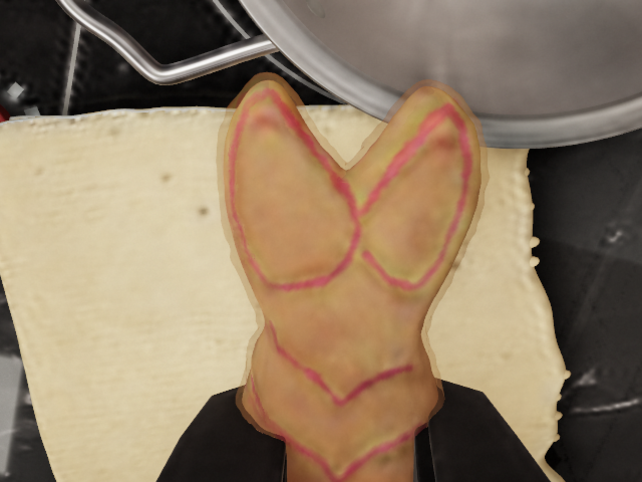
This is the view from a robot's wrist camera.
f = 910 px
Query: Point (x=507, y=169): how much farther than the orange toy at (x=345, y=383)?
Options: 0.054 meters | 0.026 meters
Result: 0.054 meters
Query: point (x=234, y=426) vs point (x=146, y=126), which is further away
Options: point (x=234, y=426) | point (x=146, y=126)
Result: point (x=146, y=126)
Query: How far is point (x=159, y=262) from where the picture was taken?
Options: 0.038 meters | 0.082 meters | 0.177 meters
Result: 0.177 meters
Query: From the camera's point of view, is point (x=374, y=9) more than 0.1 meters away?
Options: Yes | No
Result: Yes
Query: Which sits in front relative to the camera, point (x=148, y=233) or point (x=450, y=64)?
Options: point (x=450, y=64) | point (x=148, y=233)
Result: point (x=450, y=64)
